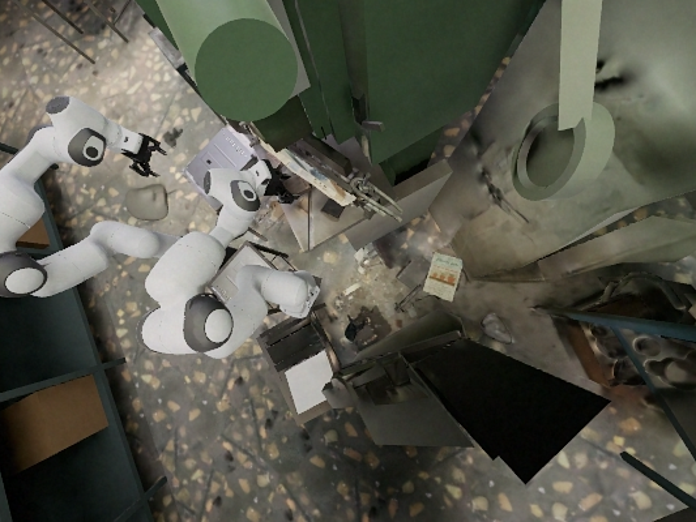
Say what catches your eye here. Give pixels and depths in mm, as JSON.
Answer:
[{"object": "silver metal panel", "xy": [231, 158], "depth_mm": 1220}, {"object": "printed paper leaflet", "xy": [440, 268], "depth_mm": 1695}]

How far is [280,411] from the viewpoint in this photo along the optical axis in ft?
5.68

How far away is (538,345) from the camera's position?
159.4cm

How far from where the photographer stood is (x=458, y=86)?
617 millimetres

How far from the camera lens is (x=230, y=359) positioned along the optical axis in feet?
5.93

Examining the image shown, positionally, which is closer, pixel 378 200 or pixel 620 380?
pixel 378 200

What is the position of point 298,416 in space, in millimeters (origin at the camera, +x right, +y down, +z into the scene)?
(-275, 840, 1306)

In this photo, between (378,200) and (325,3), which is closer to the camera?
(325,3)

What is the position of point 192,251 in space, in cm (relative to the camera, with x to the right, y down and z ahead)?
(-34.6, -2.1, 53.0)

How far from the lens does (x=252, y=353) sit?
179.4 centimetres

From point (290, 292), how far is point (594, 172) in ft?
2.45

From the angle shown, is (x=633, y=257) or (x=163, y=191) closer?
(x=633, y=257)

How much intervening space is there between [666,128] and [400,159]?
28.74 inches

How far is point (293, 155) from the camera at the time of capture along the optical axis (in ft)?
2.95

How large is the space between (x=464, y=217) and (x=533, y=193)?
94.6 cm

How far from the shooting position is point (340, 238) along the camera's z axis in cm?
180.4

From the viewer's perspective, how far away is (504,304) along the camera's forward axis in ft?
5.38

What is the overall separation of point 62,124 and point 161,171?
1634 millimetres
